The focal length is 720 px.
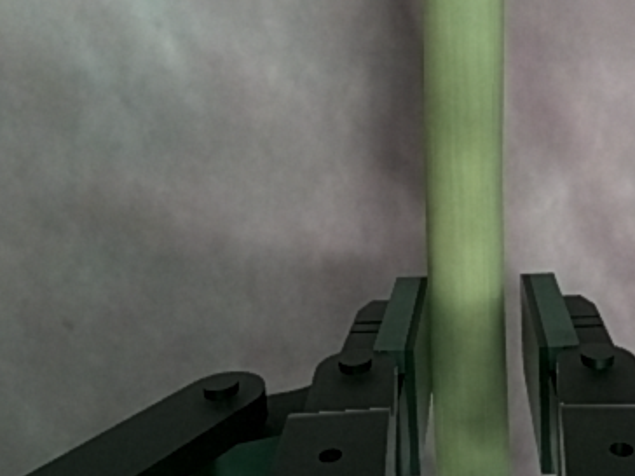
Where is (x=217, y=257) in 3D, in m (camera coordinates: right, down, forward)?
(-0.024, 0.004, 0.196)

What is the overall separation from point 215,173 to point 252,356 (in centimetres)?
5.0

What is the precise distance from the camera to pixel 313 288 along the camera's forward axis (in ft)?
0.640

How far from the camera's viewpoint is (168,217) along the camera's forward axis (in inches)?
7.69

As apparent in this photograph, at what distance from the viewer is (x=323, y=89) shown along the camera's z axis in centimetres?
17.9

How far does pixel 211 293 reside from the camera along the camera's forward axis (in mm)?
200

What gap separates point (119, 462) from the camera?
97 millimetres

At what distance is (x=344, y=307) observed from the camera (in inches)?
7.68

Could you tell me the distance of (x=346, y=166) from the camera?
0.184 meters

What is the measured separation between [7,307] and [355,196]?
9.6cm

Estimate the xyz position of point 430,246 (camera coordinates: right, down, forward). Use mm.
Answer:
(23, 1, 141)

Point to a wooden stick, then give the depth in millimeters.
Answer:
(449, 67), 127 millimeters

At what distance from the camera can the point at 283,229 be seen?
192 mm
